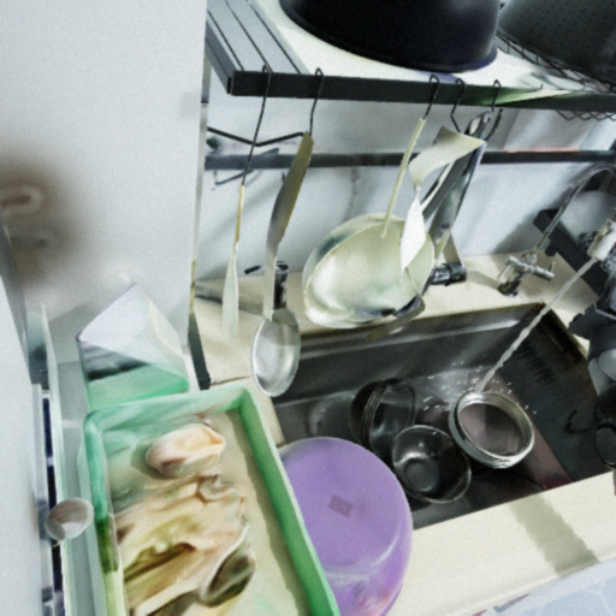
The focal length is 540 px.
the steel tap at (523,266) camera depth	103.6 centimeters.
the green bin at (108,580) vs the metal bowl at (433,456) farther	The metal bowl.
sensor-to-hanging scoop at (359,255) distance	64.5 centimeters.
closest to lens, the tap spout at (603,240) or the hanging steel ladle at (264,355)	The hanging steel ladle.
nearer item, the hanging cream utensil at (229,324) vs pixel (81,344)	Pixel (81,344).
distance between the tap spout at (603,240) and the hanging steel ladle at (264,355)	52.2 centimeters.
